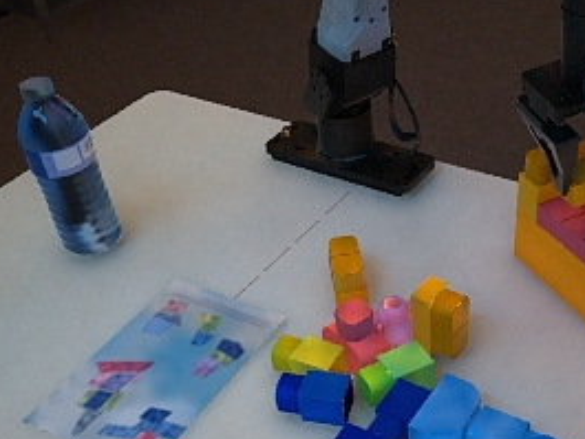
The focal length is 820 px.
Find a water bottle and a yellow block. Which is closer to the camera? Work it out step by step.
Water bottle: pixel (56, 159), depth ≈ 78.8 cm
Yellow block: pixel (314, 358), depth ≈ 68.2 cm
Compare the depths: 68.2 < 78.8
Closer: yellow block
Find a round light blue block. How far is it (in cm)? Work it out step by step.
Position in the image: (447, 415)
Edge pixels: (419, 408), (467, 428)
Size in the image = √((467 − 419)² + (428 − 408)²) = 52 px
True size ≈ 4.0 cm
Depth = focal length × true size / size in the image = 820 × 4.0 / 52 = 63.1 cm
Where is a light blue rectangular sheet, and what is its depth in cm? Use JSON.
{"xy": [129, 415], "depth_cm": 69.5}
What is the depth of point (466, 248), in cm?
82.0
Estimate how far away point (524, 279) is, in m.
0.78
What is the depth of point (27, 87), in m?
0.76
